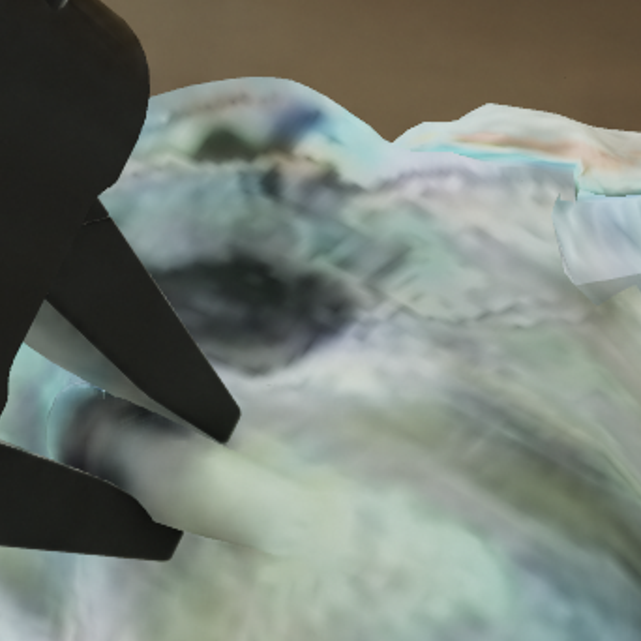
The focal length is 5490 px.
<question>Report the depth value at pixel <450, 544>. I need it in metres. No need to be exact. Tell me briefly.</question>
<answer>Pixel <450, 544> appears at a camera distance of 0.57 m.</answer>
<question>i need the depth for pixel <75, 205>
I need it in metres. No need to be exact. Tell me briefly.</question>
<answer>Relative to the camera, pixel <75, 205> sits at a depth of 0.46 m.</answer>
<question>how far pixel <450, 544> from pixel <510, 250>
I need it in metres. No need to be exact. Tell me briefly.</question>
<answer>distance from pixel <450, 544> to pixel <510, 250> is roughly 0.03 m</answer>
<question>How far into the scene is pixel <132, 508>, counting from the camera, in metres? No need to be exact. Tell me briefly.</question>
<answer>Looking through the camera, pixel <132, 508> is about 0.56 m away.</answer>
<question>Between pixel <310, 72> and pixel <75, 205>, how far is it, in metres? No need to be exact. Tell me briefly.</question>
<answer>The Euclidean distance from pixel <75, 205> to pixel <310, 72> measures 0.40 m.</answer>
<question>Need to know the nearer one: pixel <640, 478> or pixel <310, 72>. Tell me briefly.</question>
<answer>Out of pixel <640, 478> and pixel <310, 72>, closest to the camera is pixel <640, 478>.</answer>
